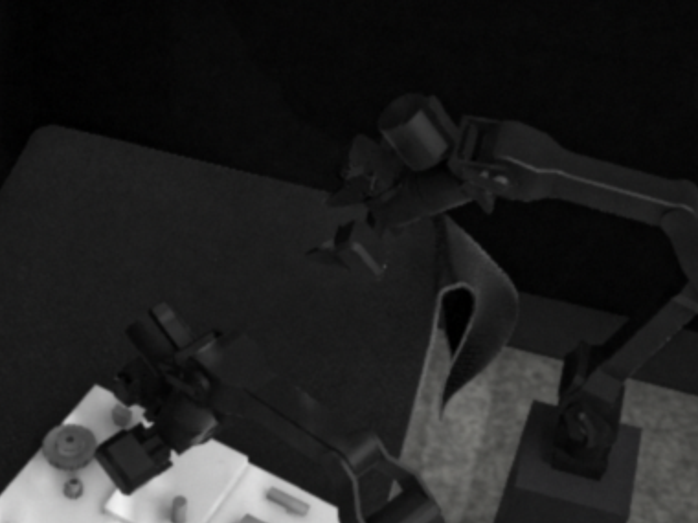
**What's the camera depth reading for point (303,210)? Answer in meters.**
2.24 m.

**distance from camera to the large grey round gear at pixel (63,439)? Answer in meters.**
1.90 m.

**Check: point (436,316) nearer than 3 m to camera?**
Yes.

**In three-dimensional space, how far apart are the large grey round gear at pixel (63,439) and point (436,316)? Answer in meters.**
0.52 m.

